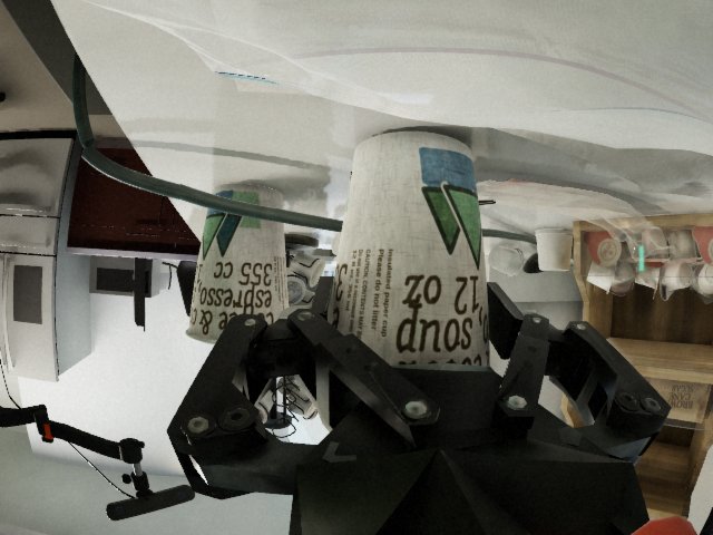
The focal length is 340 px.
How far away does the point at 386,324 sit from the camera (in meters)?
0.124

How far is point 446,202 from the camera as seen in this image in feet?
0.423

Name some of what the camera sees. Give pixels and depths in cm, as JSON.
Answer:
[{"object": "clear plastic wrapper", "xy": [506, 190], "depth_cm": 18.6}, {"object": "teal cable", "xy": [143, 184], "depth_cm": 15.6}, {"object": "white creamer pod", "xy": [558, 245], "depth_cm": 32.1}]

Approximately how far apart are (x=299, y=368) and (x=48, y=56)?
1856mm

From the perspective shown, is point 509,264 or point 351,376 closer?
point 351,376

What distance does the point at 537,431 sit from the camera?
7.1cm

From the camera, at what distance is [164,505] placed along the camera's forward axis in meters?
0.415

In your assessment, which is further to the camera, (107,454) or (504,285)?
(504,285)

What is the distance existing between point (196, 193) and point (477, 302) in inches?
6.18

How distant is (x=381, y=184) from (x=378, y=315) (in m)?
0.052

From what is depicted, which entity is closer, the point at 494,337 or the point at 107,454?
the point at 494,337

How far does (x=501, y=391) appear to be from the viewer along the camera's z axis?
0.075m

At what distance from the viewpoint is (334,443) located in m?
0.070

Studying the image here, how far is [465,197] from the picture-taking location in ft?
0.439

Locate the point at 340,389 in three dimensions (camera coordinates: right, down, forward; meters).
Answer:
(-0.005, 0.037, 0.097)

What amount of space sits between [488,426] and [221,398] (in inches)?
2.61

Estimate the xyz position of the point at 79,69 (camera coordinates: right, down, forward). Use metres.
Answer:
(-0.158, -0.113, 0.123)

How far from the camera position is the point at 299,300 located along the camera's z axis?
518 mm
